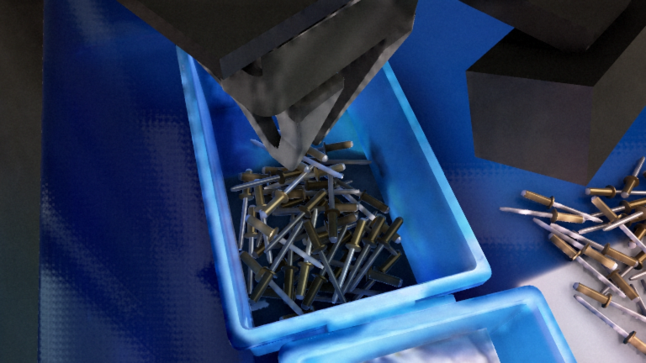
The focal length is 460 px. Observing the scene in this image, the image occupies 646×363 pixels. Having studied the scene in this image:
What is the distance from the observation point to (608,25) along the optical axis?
8.9cm

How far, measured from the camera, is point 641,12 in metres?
0.09

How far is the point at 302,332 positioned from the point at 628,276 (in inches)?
6.85

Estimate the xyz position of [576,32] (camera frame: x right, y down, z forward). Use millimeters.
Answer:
(46, -27, 84)

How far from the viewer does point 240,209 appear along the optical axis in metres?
0.22

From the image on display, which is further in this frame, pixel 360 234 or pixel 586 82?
pixel 360 234

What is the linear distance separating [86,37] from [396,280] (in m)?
0.23

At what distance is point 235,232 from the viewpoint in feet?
0.71

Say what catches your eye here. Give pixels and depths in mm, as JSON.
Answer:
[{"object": "loose rivet", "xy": [606, 248], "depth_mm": 221}]

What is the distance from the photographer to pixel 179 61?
20.4 centimetres

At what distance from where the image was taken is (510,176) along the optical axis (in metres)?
0.25

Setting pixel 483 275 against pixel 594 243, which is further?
pixel 594 243

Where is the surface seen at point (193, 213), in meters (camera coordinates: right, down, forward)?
(-0.063, 0.016, 0.222)

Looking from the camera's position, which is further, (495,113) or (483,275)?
(483,275)

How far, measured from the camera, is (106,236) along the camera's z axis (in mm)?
212

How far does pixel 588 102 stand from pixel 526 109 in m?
0.01

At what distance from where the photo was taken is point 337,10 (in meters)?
0.12

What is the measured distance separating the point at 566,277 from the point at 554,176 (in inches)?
6.05
